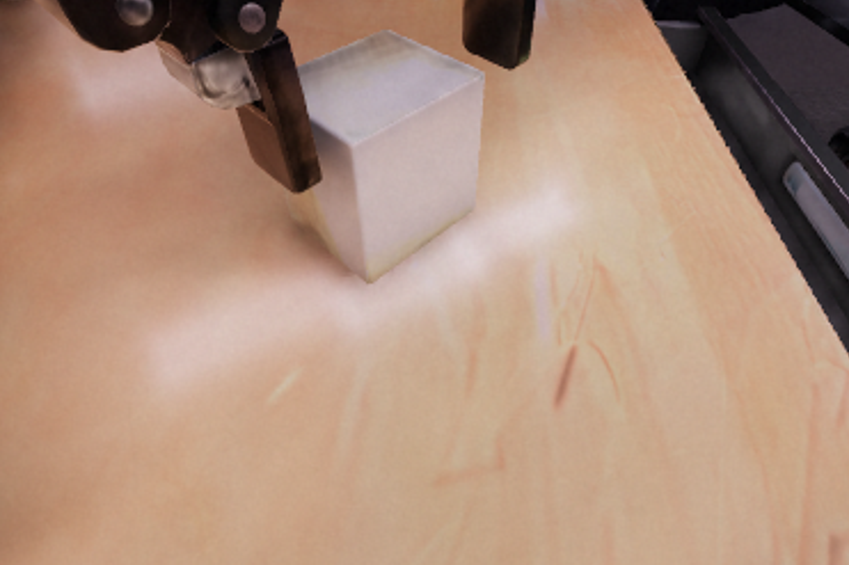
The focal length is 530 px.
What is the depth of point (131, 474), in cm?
11.5
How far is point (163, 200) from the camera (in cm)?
18.1
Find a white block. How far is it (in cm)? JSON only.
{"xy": [410, 122], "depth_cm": 12.7}
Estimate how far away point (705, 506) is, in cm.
10.7
